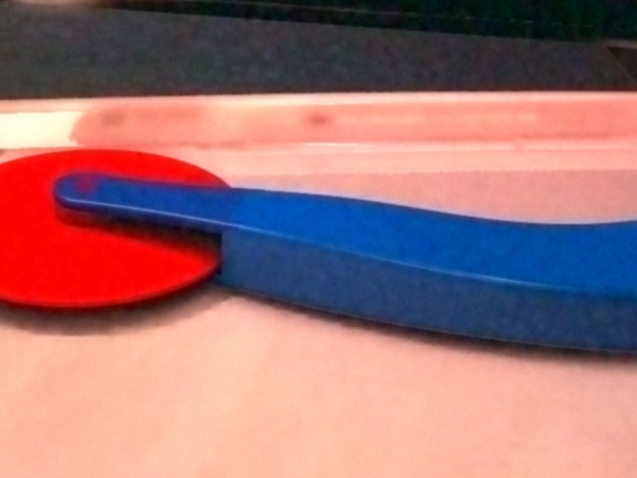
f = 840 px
**Judging from the image, how far is the blue handled utensil near x=79, y=225 from the spot at pixel x=599, y=354 (centimeters)? Tell me briefly.**
Somewhere around 9.2 centimetres.

**Compare the depth of the spot at pixel x=351, y=30 and the blue handled utensil near x=79, y=225; which is closer to the camera? Answer in a sentence.**
That would be the blue handled utensil near x=79, y=225.

**Tell me which of the spot at pixel x=599, y=354 and the spot at pixel x=160, y=133 sits nearer to the lens. Answer in a sentence.**
The closer one is the spot at pixel x=599, y=354.

